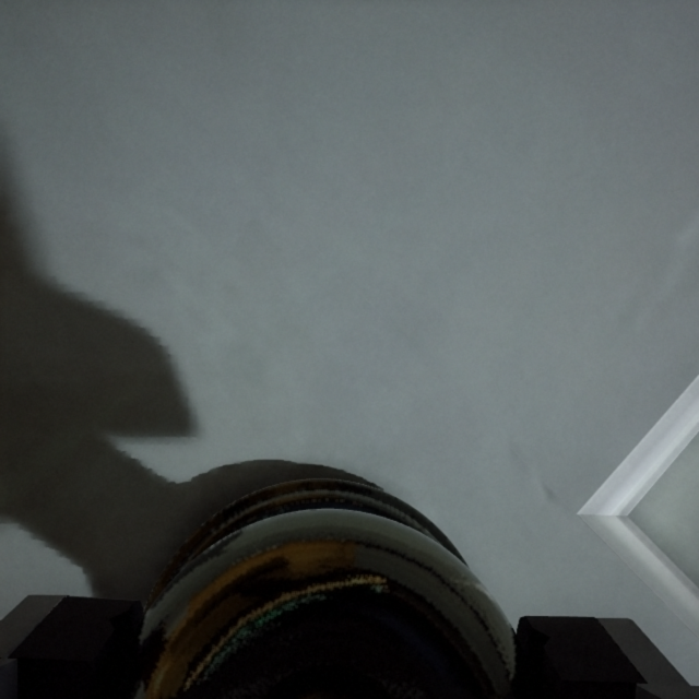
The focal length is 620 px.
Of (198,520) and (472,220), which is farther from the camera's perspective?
(472,220)

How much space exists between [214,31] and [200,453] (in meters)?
0.104

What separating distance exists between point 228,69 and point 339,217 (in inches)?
1.86

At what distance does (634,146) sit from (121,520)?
15.0 cm

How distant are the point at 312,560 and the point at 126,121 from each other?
0.118 m

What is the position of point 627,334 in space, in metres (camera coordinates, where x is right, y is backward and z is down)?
(0.065, -0.145, -0.003)

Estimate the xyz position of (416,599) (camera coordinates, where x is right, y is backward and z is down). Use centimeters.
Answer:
(0.8, -7.0, 2.8)

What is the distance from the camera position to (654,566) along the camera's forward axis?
0.446 feet

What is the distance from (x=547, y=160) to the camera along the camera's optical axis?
0.508ft

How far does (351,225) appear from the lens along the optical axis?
145mm

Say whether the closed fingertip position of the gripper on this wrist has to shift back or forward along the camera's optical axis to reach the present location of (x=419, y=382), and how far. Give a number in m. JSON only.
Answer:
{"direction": "forward", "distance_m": 0.048}

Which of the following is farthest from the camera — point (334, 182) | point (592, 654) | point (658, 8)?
point (658, 8)

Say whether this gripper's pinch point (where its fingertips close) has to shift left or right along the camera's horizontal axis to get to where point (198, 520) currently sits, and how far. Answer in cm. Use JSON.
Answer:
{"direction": "left", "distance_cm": 2.8}

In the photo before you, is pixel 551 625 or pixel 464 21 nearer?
pixel 551 625

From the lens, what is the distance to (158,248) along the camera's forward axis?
13.8 cm

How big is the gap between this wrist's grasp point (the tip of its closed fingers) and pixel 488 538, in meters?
0.052

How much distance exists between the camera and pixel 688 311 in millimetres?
148

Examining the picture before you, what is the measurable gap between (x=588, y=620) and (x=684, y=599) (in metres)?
0.069

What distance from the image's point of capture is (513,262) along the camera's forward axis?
14.7cm

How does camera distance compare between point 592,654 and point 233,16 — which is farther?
point 233,16

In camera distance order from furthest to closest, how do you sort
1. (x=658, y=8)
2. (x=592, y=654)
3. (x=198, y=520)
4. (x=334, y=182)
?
(x=658, y=8), (x=334, y=182), (x=198, y=520), (x=592, y=654)

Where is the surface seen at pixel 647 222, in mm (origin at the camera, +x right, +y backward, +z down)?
(74, -153, -32)

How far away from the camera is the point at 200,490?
0.126m

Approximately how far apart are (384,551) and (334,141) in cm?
10.7

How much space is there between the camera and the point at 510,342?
0.141 metres

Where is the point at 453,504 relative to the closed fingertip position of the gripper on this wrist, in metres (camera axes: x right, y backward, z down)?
(0.025, -0.042, -0.010)

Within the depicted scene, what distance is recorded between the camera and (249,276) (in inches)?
5.47
